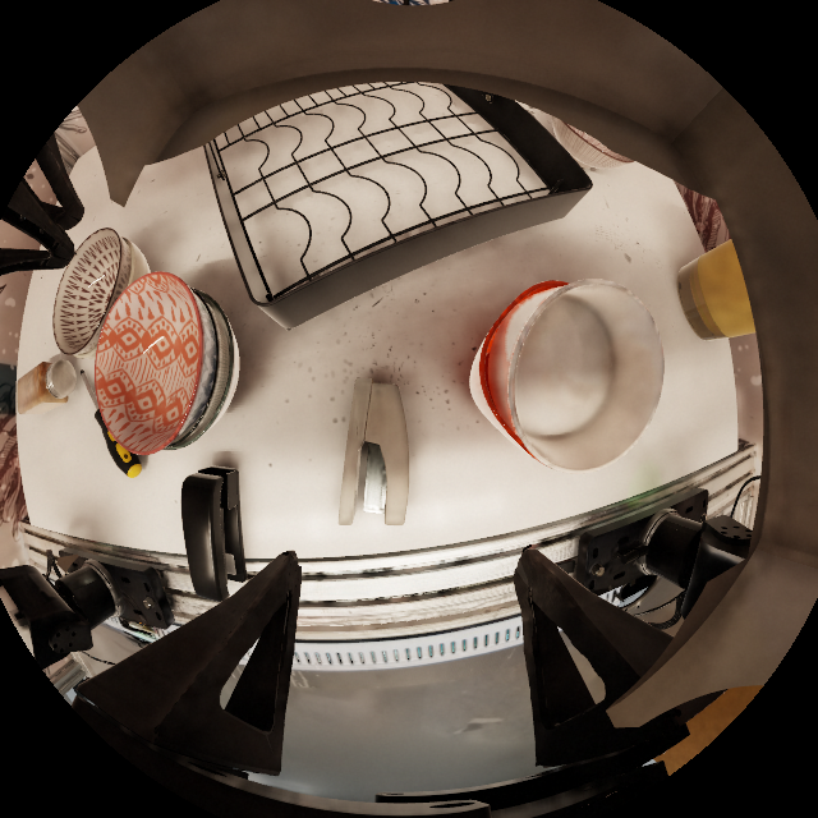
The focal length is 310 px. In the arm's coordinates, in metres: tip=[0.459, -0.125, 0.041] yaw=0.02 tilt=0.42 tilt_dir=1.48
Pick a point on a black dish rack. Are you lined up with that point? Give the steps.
Black dish rack: at (564, 173)
Where the gripper would land: (396, 489)
Gap right in the picture ≈ 0.149 m
Gap up in the picture ≈ 0.270 m
Picture right, in the arm's axes = (cos(yaw), sin(yaw)) = (cos(0.02), sin(0.02)) = (1.000, 0.020)
Picture up, in the arm's axes = (-sin(yaw), cos(yaw)) = (-0.020, 1.000)
Move = gap right × picture right + gap up × picture up = 0.149 × (1.000, 0.020) + 0.270 × (-0.020, 1.000) = (0.144, 0.273) m
Target = tip + move = (0.459, -0.125) + (0.144, 0.273) = (0.603, 0.148) m
Distance to move = √(0.144² + 0.273²) = 0.309 m
Lined up (within 0.02 m)? 0.309 ≥ 0.02, so no
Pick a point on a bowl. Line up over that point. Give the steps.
Bowl: at (223, 343)
Where the gripper would land: (396, 489)
Gap right in the picture ≈ -0.111 m
Gap up in the picture ≈ 0.096 m
Picture right, in the arm's axes = (cos(yaw), sin(yaw)) = (cos(0.02), sin(0.02)) = (1.000, 0.020)
Picture up, in the arm's axes = (-sin(yaw), cos(yaw)) = (-0.020, 1.000)
Move = gap right × picture right + gap up × picture up = -0.111 × (1.000, 0.020) + 0.096 × (-0.020, 1.000) = (-0.113, 0.094) m
Target = tip + move = (0.459, -0.125) + (-0.113, 0.094) = (0.346, -0.031) m
Distance to move = √((-0.113)² + 0.094²) = 0.147 m
Lined up already (within 0.02 m)? 0.147 ≥ 0.02, so no
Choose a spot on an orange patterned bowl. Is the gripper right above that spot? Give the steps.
Orange patterned bowl: at (152, 315)
Where the gripper would land: (396, 489)
Gap right in the picture ≈ -0.184 m
Gap up in the picture ≈ 0.125 m
Picture right, in the arm's axes = (cos(yaw), sin(yaw)) = (cos(0.02), sin(0.02)) = (1.000, 0.020)
Picture up, in the arm's axes = (-sin(yaw), cos(yaw)) = (-0.020, 1.000)
Move = gap right × picture right + gap up × picture up = -0.184 × (1.000, 0.020) + 0.125 × (-0.020, 1.000) = (-0.186, 0.121) m
Target = tip + move = (0.459, -0.125) + (-0.186, 0.121) = (0.273, -0.004) m
Distance to move = √((-0.186)² + 0.121²) = 0.222 m
Lined up (within 0.02 m)? 0.222 ≥ 0.02, so no
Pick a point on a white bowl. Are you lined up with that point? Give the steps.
White bowl: at (596, 407)
Where the gripper would land: (396, 489)
Gap right in the picture ≈ 0.141 m
Gap up in the picture ≈ 0.057 m
Picture right, in the arm's axes = (cos(yaw), sin(yaw)) = (cos(0.02), sin(0.02)) = (1.000, 0.020)
Picture up, in the arm's axes = (-sin(yaw), cos(yaw)) = (-0.020, 1.000)
Move = gap right × picture right + gap up × picture up = 0.141 × (1.000, 0.020) + 0.057 × (-0.020, 1.000) = (0.140, 0.060) m
Target = tip + move = (0.459, -0.125) + (0.140, 0.060) = (0.599, -0.065) m
Distance to move = √(0.140² + 0.060²) = 0.152 m
Lined up (within 0.02 m)? 0.152 ≥ 0.02, so no
